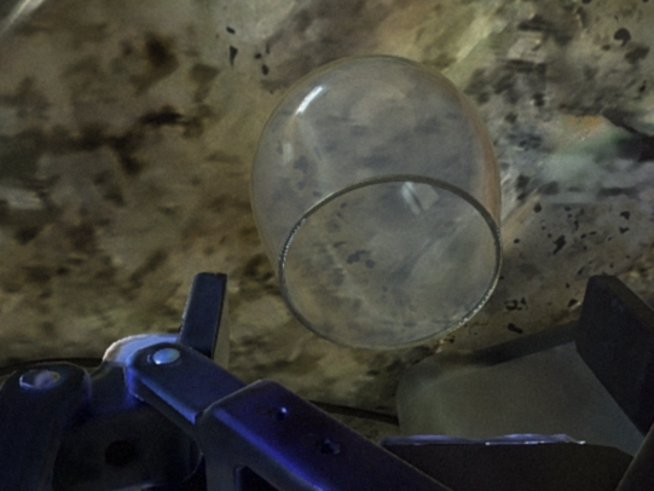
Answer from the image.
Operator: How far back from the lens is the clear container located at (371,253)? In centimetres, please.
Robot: 26.6cm
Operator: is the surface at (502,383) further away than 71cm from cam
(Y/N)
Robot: N
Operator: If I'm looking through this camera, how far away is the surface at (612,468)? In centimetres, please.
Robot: 9.2cm
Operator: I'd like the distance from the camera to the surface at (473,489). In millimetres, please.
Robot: 87mm
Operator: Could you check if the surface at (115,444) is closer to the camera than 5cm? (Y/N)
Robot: N
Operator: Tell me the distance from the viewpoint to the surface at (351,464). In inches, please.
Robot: 3.1in
